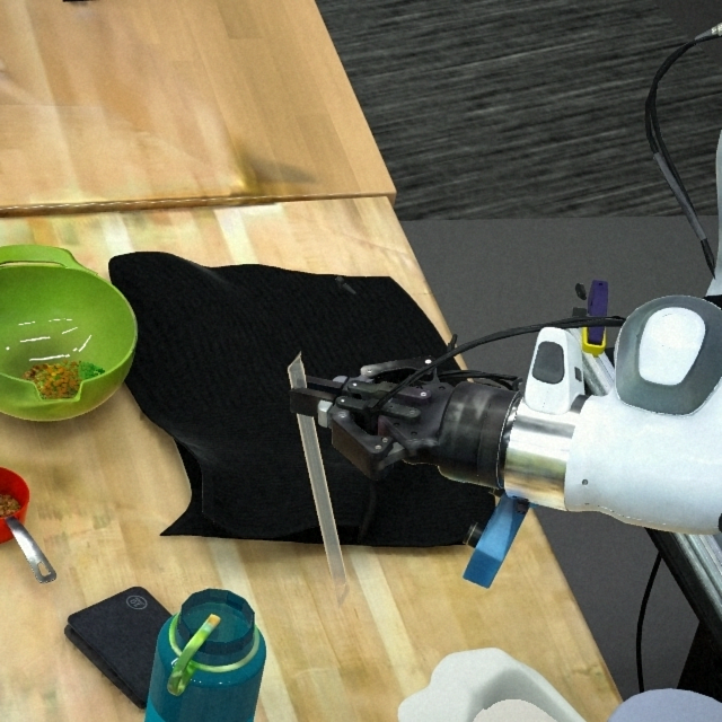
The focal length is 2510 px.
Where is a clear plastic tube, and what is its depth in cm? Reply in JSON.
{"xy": [310, 440], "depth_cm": 195.4}
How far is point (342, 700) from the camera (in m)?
2.284
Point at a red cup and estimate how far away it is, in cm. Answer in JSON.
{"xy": [16, 521], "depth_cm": 233.5}
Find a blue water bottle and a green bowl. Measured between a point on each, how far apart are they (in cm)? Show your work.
Blue water bottle: pixel (204, 636), depth ≈ 202.8 cm
Green bowl: pixel (51, 315), depth ≈ 256.5 cm
Difference across the image ≈ 33.0 cm
Depth difference = 256.5 - 202.8 = 53.7 cm
Distance = √(difference across the image² + depth difference²) = √(33.0² + 53.7²) = 63.0 cm
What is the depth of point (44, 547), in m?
2.366
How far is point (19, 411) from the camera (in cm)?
243.1
